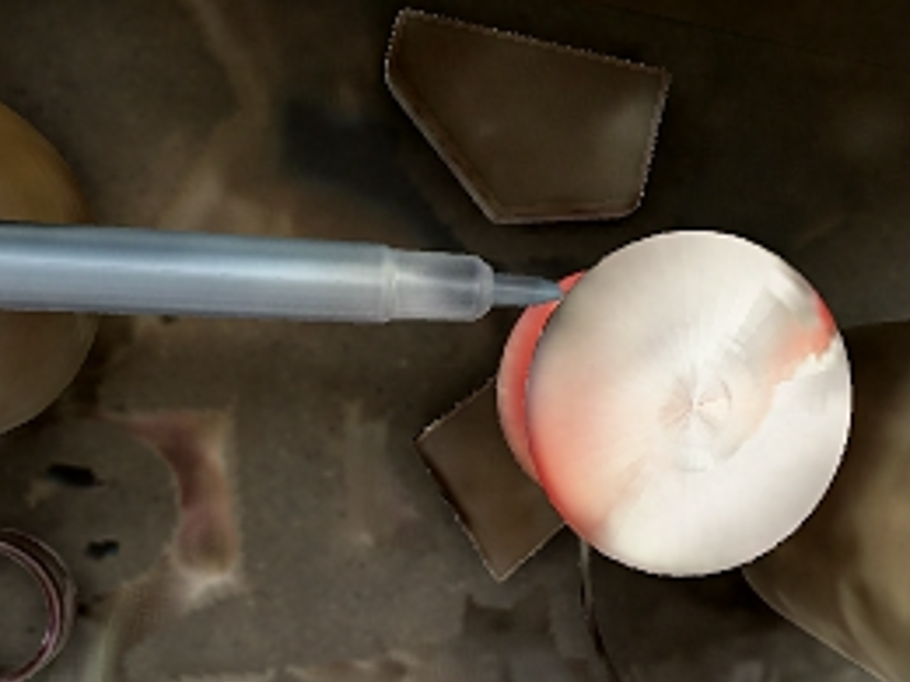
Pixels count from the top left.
To fit around the red spool, the fingers should spread 0.055m.
Depth comparison of the red spool and the small metal plate at pixel (523,515): the farther is the small metal plate.
